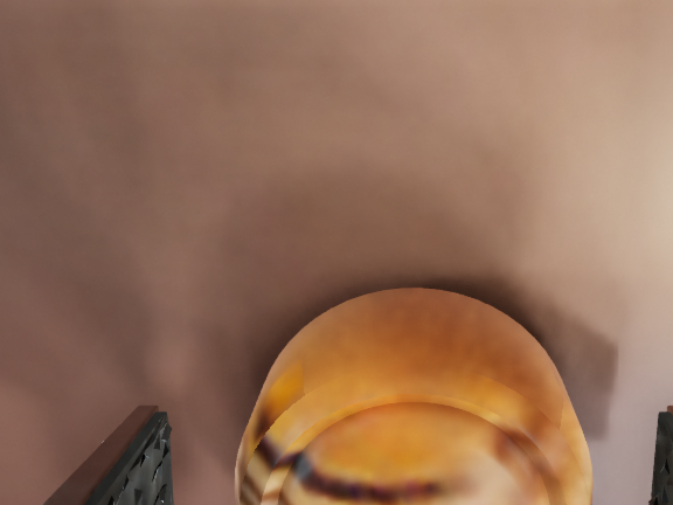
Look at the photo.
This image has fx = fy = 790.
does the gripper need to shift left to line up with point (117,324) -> yes
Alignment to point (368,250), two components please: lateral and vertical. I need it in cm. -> 0.9 left; 3.9 up
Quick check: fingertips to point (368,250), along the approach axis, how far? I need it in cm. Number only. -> 1.8
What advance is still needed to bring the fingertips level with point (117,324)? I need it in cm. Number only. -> 2.0
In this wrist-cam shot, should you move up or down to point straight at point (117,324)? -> up
